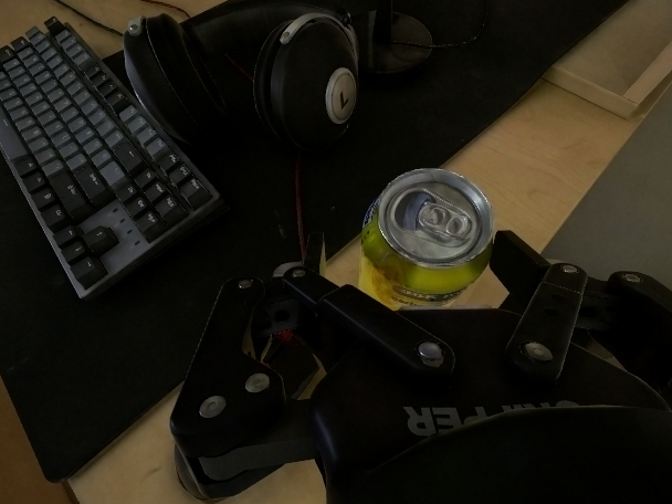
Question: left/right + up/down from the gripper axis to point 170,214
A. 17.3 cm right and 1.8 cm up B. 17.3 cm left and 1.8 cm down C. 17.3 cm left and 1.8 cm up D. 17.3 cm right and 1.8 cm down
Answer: B

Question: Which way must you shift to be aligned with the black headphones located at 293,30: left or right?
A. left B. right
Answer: A

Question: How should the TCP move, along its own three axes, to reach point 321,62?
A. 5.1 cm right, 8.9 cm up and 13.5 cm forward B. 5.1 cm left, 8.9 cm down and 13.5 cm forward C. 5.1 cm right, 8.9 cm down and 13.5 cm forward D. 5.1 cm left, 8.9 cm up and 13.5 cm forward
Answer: D

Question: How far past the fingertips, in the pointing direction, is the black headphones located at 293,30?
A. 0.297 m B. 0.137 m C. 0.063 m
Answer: B

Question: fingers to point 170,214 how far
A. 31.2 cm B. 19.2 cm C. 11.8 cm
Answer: B

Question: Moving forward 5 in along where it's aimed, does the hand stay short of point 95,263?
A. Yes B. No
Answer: B

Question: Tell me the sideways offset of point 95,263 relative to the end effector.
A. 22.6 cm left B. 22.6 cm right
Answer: A

